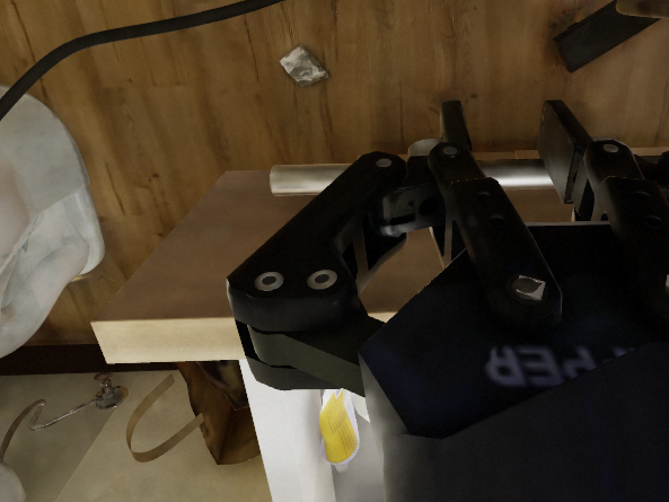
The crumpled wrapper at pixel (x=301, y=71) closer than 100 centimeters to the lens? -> Yep.
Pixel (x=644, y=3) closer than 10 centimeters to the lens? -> Nope.
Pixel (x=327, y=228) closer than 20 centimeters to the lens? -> Yep.
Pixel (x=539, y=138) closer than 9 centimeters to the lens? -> Nope.
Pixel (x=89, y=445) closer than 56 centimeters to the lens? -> Nope.
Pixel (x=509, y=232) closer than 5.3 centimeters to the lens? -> Nope.
